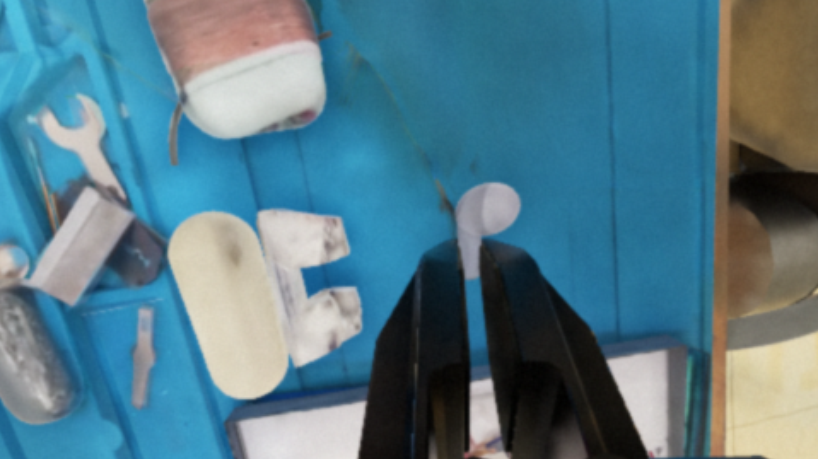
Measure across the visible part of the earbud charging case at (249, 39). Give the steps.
Physical size ≈ 4.4 cm
Edge pixels: (162, 55), (315, 28)
Apparent size = √((315 - 162)² + (55 - 28)²) = 155 px
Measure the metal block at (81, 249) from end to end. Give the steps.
Physical size ≈ 3.9 cm
Edge pixels: (54, 296), (113, 198)
Apparent size = √((113 - 54)² + (296 - 198)²) = 114 px
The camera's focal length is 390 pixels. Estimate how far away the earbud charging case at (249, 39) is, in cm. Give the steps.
Distance = focal length · physical size / apparent size = 390 · 4.4 / 155 = 11.1 cm
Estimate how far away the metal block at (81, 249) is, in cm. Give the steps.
Distance = focal length · physical size / apparent size = 390 · 3.9 / 114 = 13.3 cm
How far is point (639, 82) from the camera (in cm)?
14.7
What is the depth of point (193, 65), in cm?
11.2
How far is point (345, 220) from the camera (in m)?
0.148
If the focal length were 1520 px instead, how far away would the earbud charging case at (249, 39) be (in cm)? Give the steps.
Distance = focal length · physical size / apparent size = 1520 · 4.4 / 155 = 43.1 cm
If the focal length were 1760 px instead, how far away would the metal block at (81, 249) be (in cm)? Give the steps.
Distance = focal length · physical size / apparent size = 1760 · 3.9 / 114 = 60.2 cm
